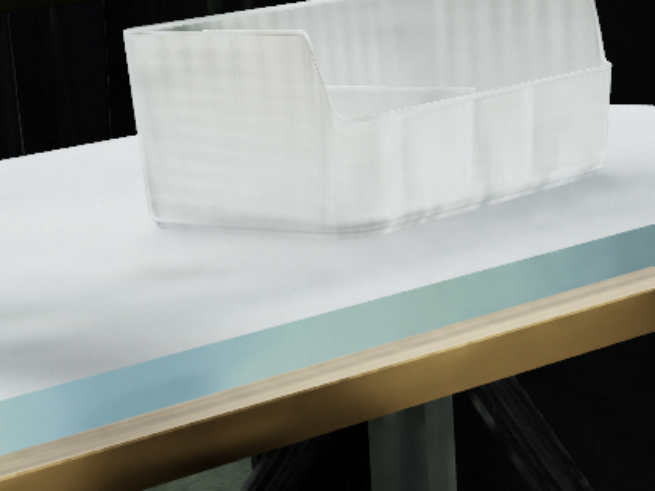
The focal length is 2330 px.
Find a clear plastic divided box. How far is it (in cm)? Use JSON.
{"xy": [261, 173], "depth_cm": 104.0}
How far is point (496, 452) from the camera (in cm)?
284.4
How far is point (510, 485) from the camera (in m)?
2.844
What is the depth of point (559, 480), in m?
2.358
